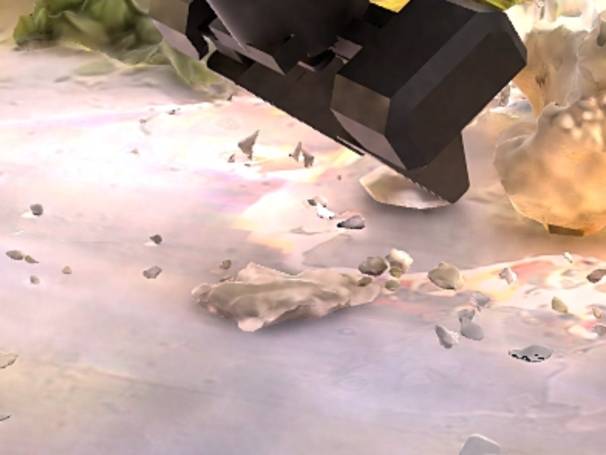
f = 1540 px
[INFO] estimated 3D distance, the spot at 546,158 to the spot at 348,56 (millimeters): 85
[INFO] est. distance the spot at 526,198 to the spot at 512,146 (millimeters): 24
[INFO] the spot at 370,76 distance from the spot at 497,71 (millimeters): 44
